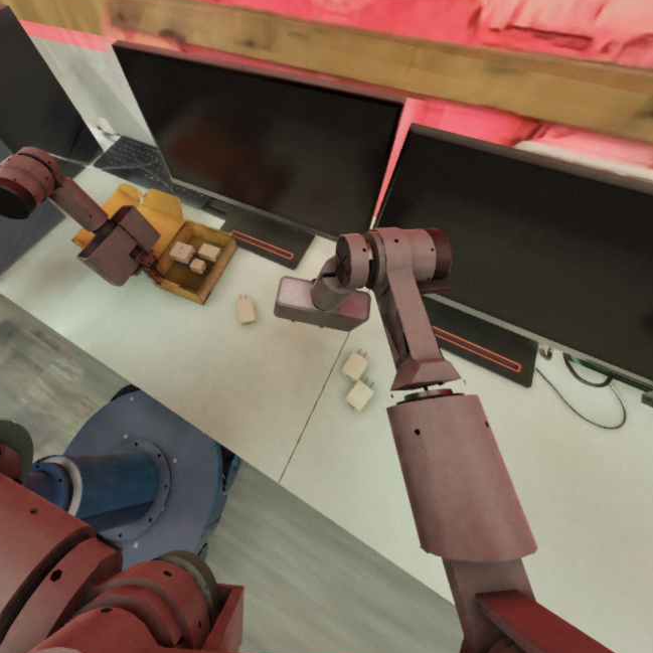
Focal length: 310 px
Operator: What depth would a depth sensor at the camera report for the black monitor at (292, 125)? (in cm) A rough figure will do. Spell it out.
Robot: forty-three centimetres
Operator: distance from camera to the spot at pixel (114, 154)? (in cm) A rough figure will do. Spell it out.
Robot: seventy-eight centimetres
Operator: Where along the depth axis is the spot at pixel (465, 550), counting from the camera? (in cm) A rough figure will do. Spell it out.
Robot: twenty-four centimetres
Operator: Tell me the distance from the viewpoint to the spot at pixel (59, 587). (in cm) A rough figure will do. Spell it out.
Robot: twenty-one centimetres
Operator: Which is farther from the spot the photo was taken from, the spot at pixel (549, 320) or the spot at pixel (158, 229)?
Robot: the spot at pixel (158, 229)
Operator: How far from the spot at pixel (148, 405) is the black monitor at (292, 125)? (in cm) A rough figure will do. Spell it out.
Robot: ninety-nine centimetres
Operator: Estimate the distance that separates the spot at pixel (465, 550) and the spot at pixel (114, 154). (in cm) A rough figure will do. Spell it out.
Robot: one hundred twelve centimetres
